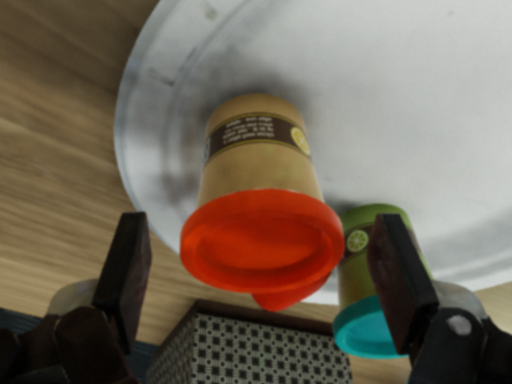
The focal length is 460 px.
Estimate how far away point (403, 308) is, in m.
0.121
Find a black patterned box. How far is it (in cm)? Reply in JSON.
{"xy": [308, 324], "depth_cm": 31.1}
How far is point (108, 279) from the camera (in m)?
0.119
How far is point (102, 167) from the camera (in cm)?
19.7
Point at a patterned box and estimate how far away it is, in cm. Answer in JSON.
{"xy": [282, 378], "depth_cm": 27.7}
